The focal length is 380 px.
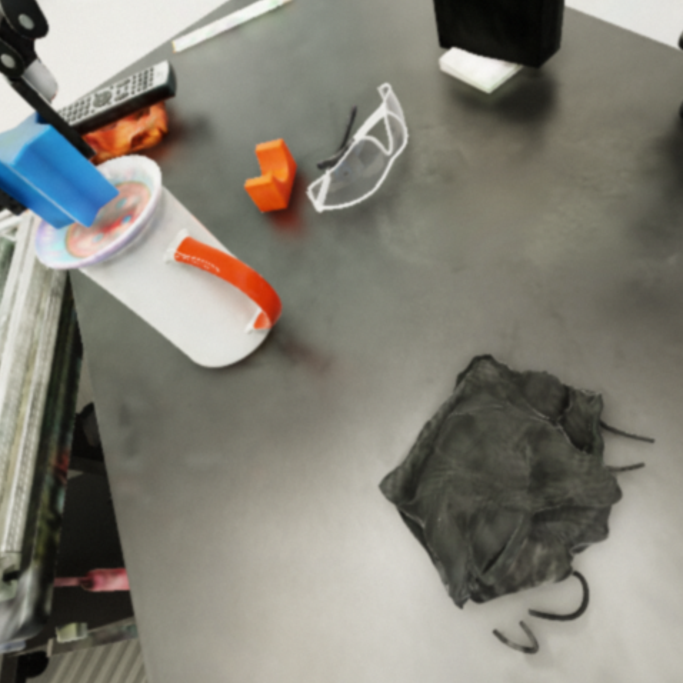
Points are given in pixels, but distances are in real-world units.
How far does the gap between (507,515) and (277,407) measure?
18.5 cm

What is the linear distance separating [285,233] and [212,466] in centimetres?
22.7

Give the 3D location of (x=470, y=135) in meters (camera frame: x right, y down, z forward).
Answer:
(0.126, -0.185, 0.379)

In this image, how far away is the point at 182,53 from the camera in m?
0.72

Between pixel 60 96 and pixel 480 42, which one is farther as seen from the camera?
pixel 60 96

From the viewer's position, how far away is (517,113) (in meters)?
0.37

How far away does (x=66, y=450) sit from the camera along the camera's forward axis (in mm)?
447

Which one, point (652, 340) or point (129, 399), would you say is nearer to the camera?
point (652, 340)

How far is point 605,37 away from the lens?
379mm

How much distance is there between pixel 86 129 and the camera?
0.62 m

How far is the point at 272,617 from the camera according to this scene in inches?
8.59

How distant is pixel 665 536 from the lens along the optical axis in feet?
0.52

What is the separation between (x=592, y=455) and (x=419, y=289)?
175 millimetres

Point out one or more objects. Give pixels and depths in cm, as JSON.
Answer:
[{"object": "clear safety glasses", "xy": [370, 166], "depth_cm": 37.3}, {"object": "blue toy block", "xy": [79, 196], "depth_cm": 25.7}, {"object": "long thin whitish strip", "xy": [213, 29], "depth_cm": 71.2}, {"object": "black cloth bag", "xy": [492, 502], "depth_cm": 17.6}, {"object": "orange toy block", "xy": [280, 177], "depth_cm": 43.2}]

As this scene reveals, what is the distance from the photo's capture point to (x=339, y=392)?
0.28 meters

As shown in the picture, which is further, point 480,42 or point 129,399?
point 480,42

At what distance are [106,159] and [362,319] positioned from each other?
0.49 meters

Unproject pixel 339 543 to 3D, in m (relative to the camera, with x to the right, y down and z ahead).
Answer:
(0.000, 0.129, 0.226)
